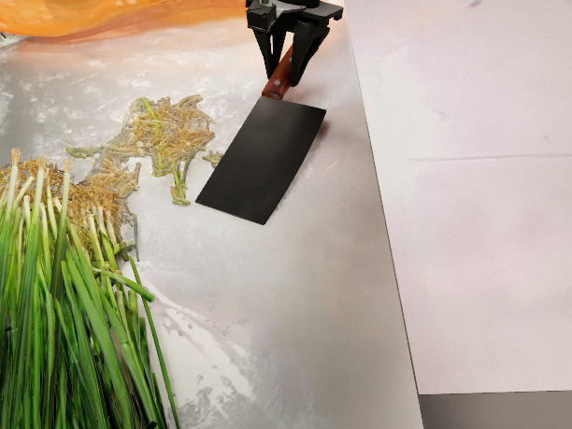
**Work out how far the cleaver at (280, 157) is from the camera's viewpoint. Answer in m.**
0.983

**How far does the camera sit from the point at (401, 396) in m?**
0.783

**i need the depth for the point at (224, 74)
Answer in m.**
1.119

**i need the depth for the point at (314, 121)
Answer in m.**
1.013

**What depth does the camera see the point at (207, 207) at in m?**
0.951

